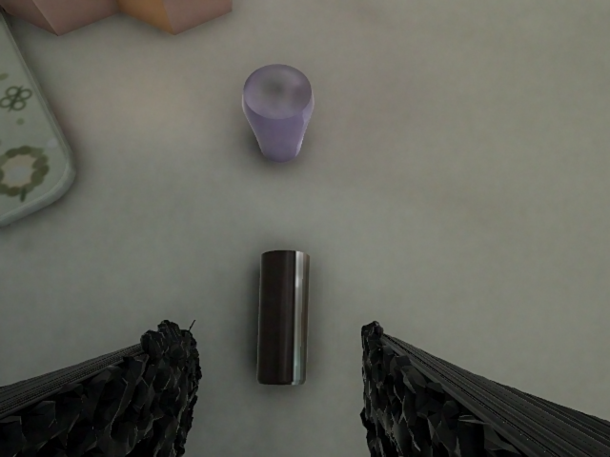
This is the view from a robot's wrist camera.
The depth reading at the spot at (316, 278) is 0.134 m.
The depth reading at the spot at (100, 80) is 0.162 m.
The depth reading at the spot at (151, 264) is 0.134 m.
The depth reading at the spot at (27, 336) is 0.124 m.
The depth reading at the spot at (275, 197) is 0.145 m.
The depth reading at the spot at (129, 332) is 0.125 m.
